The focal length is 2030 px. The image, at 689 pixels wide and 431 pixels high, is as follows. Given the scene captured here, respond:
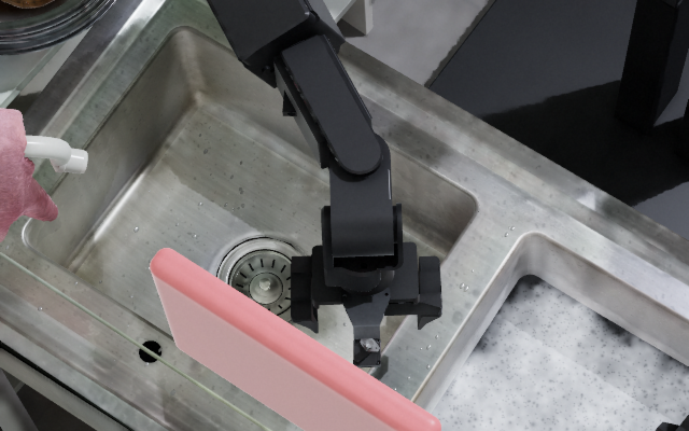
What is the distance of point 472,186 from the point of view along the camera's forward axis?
215.2 cm

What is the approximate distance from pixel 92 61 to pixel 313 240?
0.334 m

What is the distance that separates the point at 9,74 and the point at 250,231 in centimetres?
33.8

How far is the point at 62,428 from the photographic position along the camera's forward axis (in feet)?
9.311

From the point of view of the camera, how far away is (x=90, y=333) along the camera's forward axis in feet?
6.900

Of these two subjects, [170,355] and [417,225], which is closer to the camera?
[170,355]

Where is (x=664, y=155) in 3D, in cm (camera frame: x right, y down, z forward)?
(42.6, -8.0, 269.7)

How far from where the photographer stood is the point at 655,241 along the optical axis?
2.111 meters

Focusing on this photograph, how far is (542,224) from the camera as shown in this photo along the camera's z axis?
2.133 m

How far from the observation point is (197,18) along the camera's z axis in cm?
224.0

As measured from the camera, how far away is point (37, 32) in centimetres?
210.6

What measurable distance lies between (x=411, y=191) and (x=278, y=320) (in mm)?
902

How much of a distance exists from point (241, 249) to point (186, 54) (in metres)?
0.234

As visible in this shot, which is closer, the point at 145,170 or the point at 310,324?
the point at 310,324

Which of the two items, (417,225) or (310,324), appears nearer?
(310,324)

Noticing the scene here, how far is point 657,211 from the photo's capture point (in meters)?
2.666

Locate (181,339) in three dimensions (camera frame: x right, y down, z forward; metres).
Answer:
(-0.120, 0.091, 1.487)
